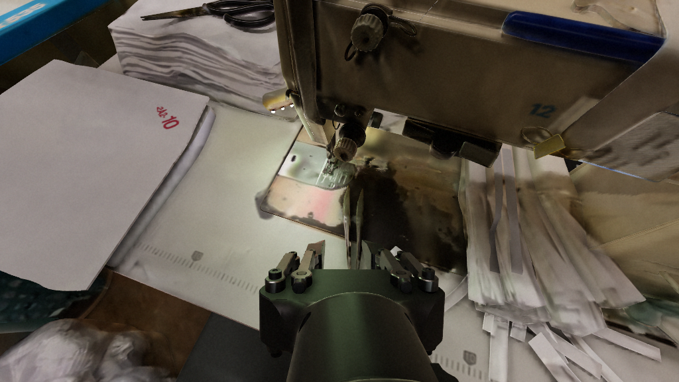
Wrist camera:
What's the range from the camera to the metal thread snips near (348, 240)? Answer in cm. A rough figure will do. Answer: 26 cm
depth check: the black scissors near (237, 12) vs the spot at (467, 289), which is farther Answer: the black scissors near (237, 12)
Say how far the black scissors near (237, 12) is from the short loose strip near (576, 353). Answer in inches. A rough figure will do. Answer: 24 in
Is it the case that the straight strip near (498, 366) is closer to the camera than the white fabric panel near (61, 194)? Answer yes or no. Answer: yes
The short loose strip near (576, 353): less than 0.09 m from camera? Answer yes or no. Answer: no
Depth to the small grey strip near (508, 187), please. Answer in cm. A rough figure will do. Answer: 25 cm
